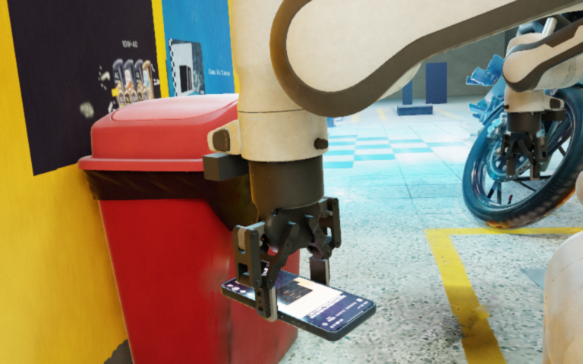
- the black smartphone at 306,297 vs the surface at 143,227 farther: surface at 143,227
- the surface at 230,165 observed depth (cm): 52.9
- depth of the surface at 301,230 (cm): 52.7
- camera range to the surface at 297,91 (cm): 36.8
